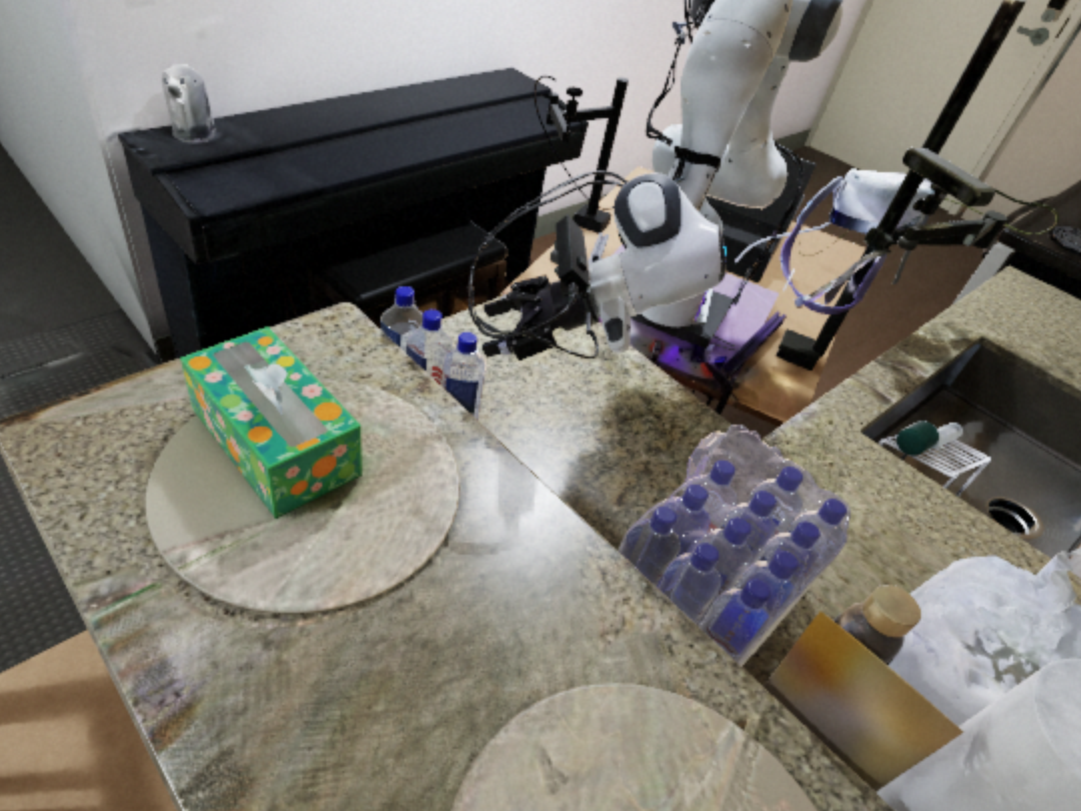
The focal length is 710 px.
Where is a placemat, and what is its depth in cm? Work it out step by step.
Location: (315, 563)
Edges: (156, 547), (454, 455)
Size in pixels = √((454 − 156)² + (547 − 455)²) = 312 px
True size ≈ 37.3 cm
Depth = focal length × true size ÷ size in pixels = 710 × 37.3 ÷ 312 = 84.9 cm
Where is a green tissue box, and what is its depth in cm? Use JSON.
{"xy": [239, 409], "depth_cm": 84.5}
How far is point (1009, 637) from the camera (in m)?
0.788
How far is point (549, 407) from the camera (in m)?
1.229
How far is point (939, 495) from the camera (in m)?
1.187
